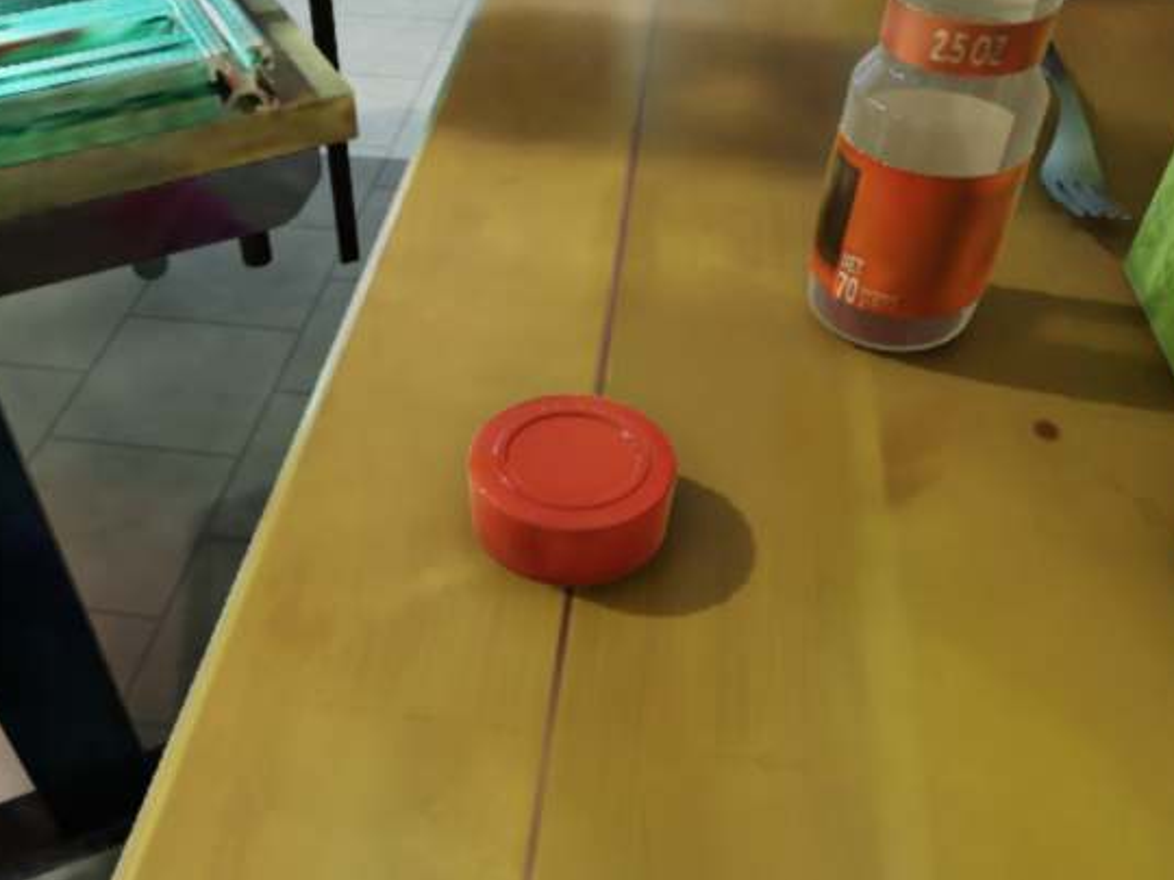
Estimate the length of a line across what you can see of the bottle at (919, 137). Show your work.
Actual size ≈ 5.1 cm
Edge pixels: (841, 118), (1027, 165)
Apparent size = √((1027 − 841)² + (165 − 118)²) = 192 px
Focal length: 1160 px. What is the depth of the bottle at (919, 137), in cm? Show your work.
Distance = focal length × actual size ÷ apparent size = 1160 × 5.1 ÷ 192 = 30.8 cm
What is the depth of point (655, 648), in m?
0.277
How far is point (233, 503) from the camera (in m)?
1.592
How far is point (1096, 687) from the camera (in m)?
0.266
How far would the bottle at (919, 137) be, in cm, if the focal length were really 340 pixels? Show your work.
Distance = focal length × actual size ÷ apparent size = 340 × 5.1 ÷ 192 = 9.0 cm
